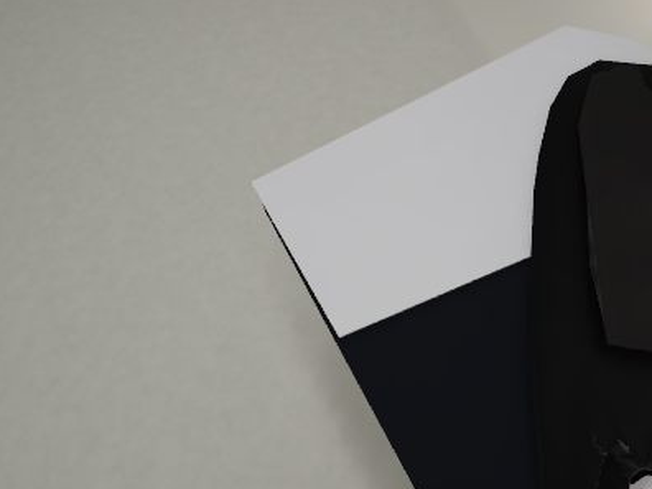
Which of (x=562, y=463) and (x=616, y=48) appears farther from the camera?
(x=616, y=48)

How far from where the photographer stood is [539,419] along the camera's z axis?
1.449 ft

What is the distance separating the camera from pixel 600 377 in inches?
16.62

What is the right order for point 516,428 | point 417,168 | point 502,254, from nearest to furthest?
point 516,428, point 502,254, point 417,168

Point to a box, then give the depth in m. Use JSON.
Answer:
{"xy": [410, 326], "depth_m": 0.512}

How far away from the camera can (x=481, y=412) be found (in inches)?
18.28

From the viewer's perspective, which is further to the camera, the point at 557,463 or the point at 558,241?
the point at 558,241

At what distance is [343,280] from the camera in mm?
542

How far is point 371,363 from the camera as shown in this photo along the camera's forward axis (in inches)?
19.80

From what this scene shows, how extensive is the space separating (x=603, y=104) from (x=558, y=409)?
1.097ft

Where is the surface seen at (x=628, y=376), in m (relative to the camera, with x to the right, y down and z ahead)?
(0.244, 0.107, 0.415)

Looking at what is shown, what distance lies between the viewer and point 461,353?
49.1 centimetres

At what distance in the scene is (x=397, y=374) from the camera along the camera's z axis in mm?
493

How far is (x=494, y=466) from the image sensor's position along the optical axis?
443 mm

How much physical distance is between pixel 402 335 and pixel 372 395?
6.2 cm

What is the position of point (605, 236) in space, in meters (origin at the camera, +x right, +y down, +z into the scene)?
(0.251, -0.007, 0.461)

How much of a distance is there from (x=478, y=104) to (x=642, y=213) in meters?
0.23

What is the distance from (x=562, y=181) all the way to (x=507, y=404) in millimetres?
230
